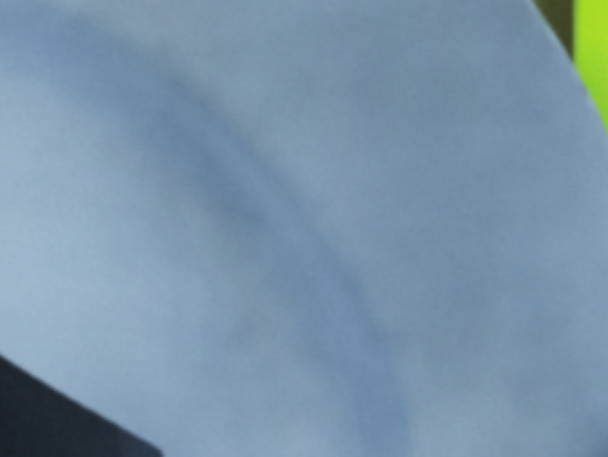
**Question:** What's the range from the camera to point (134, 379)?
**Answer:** 11.7 cm from the camera.

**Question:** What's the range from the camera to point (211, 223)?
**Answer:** 10.6 cm from the camera.

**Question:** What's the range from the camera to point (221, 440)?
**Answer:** 11.9 cm from the camera.

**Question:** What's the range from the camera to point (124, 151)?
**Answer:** 10.4 cm from the camera.

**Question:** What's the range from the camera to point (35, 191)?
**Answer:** 10.9 cm from the camera.

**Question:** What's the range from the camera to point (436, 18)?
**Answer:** 7.4 cm from the camera.

